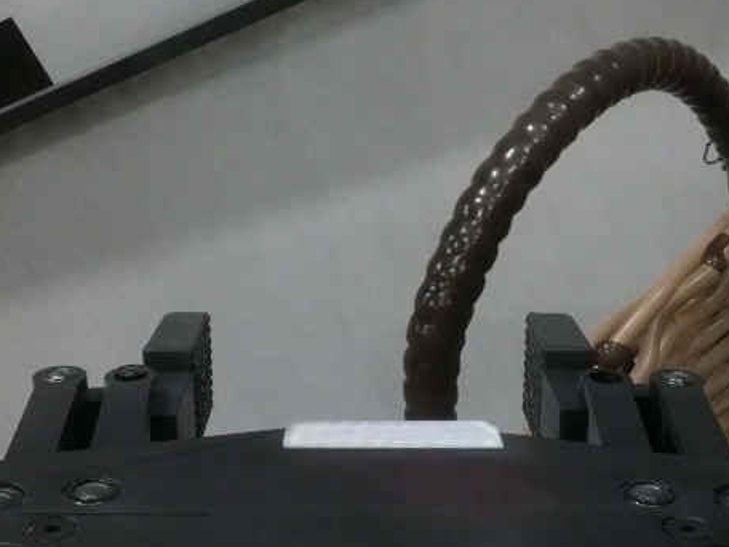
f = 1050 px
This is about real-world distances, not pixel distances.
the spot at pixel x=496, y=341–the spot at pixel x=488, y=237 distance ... 47 centimetres
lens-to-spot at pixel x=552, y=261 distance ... 62 centimetres
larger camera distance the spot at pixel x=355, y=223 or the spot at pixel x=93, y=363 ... The spot at pixel x=93, y=363
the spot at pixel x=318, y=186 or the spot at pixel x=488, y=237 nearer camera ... The spot at pixel x=488, y=237
